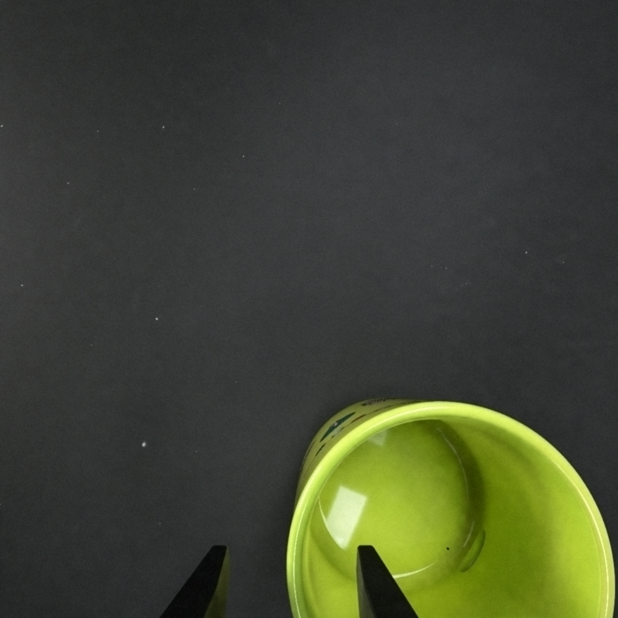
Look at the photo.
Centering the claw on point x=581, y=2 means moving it 154 millimeters to the right and 178 millimeters up.
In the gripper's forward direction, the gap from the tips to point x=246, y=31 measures 195 millimeters.
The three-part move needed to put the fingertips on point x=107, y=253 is 97 millimeters to the left, 53 millimeters up and 134 millimeters forward.
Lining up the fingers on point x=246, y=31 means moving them 30 millimeters to the left and 162 millimeters up.
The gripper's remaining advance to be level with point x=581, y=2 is 203 millimeters.
